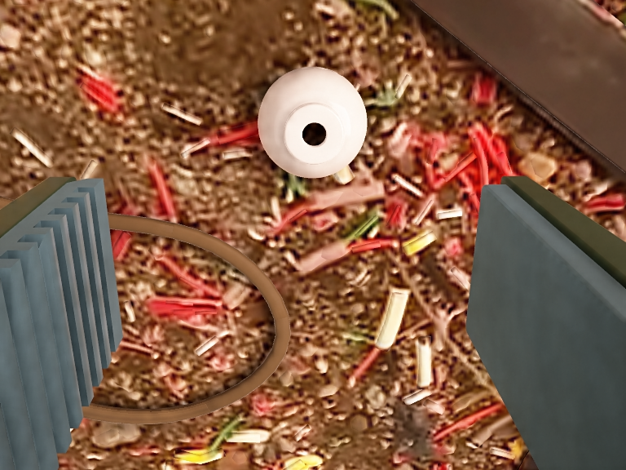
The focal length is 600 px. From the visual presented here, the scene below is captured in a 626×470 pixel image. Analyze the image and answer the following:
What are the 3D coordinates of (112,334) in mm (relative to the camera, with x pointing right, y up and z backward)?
(-28, -14, -83)

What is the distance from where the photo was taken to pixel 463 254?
0.215 m

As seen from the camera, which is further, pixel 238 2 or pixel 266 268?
pixel 266 268

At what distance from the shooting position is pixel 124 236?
20.6cm

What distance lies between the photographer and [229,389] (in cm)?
22.8

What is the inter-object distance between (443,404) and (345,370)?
43mm

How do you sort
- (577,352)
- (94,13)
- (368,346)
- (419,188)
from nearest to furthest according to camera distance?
(577,352)
(94,13)
(419,188)
(368,346)

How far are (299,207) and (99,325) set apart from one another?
0.436ft

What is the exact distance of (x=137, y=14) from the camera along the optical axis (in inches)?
7.21

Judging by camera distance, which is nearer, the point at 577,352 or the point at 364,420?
the point at 577,352

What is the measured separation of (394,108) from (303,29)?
3.8 centimetres

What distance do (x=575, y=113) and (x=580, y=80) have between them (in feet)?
0.034

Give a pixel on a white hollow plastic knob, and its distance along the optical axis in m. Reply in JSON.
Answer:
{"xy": [288, 105], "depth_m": 0.176}

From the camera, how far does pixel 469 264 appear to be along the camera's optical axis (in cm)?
21.6

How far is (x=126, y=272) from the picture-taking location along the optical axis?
0.700 feet

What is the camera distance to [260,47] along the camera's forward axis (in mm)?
188

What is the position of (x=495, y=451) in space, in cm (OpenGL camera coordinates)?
(7.5, -8.8, -24.4)

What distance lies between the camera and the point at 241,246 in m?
0.211

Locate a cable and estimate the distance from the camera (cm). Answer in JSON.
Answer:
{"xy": [134, 419], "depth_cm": 22.9}
